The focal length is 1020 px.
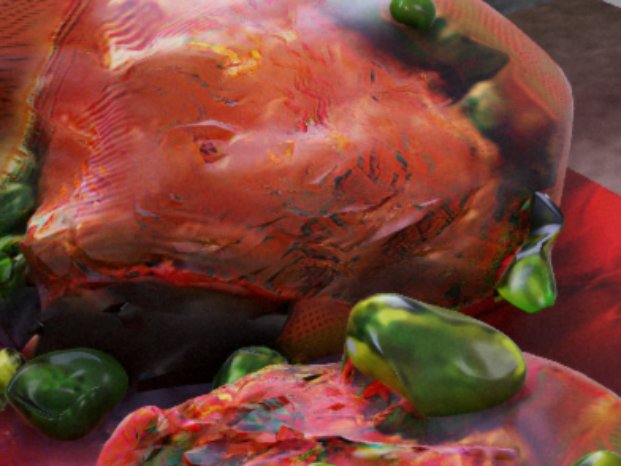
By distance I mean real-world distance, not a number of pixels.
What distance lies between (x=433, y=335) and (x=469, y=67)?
51.3cm

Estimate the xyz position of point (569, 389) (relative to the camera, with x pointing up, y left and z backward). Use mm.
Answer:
(-106, -176, -705)

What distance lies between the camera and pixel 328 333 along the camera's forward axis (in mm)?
931

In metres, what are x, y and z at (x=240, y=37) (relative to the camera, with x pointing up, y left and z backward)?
(0.192, 0.069, -1.001)

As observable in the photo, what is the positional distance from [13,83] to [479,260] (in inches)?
18.74

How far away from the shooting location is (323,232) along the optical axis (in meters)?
0.921

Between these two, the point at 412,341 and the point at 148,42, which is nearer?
the point at 412,341

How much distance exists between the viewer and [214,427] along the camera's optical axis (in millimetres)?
646

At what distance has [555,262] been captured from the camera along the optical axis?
1.191 m

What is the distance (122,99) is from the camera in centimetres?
92.8

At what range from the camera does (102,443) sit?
33.75 inches

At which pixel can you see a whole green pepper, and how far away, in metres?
(419, 7), 1.103 metres

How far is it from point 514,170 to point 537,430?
0.408 metres

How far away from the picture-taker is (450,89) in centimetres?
108.4

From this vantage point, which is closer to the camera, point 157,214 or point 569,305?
point 157,214

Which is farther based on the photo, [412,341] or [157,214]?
[157,214]

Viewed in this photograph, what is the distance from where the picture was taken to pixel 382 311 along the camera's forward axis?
2.271 feet

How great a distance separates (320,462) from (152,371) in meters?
0.324
